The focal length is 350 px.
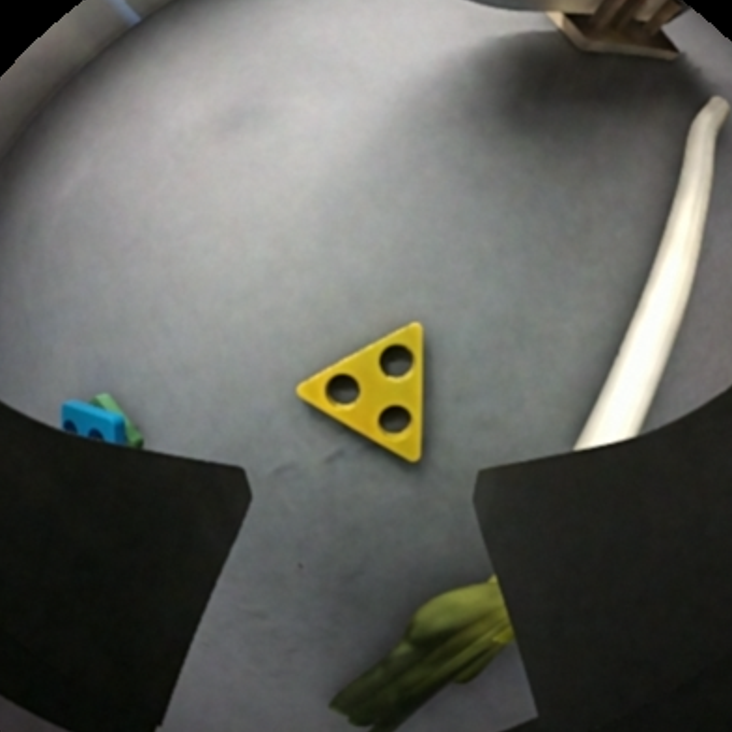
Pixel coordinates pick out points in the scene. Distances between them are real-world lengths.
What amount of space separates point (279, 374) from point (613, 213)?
0.16 m

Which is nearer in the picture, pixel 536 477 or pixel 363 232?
pixel 536 477

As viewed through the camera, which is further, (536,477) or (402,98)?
(402,98)

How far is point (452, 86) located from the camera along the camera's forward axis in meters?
0.12

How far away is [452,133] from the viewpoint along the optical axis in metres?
0.12

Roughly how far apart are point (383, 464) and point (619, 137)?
0.652ft

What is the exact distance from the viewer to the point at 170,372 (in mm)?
133

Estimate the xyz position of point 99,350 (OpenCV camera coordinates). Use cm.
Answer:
(-12.8, -1.2, 13.4)

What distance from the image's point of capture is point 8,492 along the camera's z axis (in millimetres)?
22

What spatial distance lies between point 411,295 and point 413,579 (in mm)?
123

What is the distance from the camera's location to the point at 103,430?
0.12m

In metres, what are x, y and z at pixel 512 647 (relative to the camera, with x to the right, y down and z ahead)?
(0.083, 0.157, 0.137)

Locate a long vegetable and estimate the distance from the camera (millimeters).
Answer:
[648,355], 104 millimeters

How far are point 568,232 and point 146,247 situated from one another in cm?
18.2

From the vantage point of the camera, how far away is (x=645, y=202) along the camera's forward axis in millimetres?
119

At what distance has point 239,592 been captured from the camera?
0.14 m

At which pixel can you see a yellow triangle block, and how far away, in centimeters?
(380, 398), 12.1 centimeters

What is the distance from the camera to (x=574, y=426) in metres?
0.13
